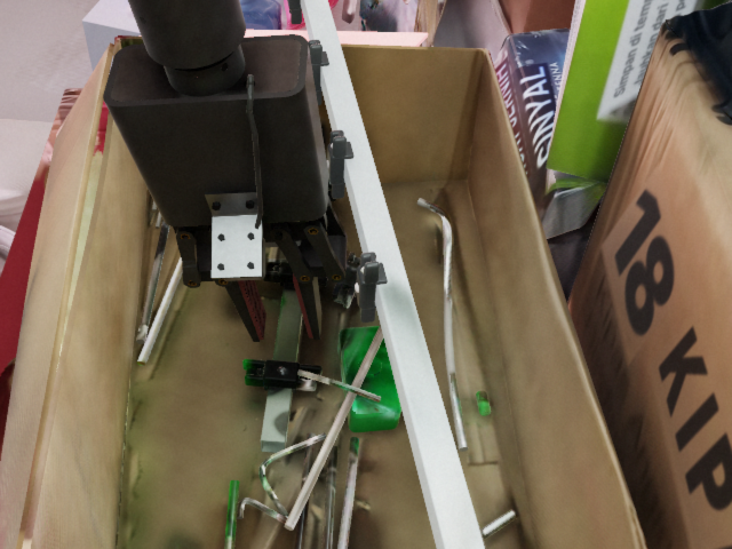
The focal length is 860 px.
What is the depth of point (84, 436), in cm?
46.2
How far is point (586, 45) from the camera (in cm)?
49.2
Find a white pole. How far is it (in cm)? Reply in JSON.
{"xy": [416, 395], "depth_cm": 41.6}
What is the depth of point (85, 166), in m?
0.517
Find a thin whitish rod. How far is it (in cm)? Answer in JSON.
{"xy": [318, 463], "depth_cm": 53.0}
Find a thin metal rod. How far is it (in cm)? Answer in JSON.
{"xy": [451, 372], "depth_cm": 60.9}
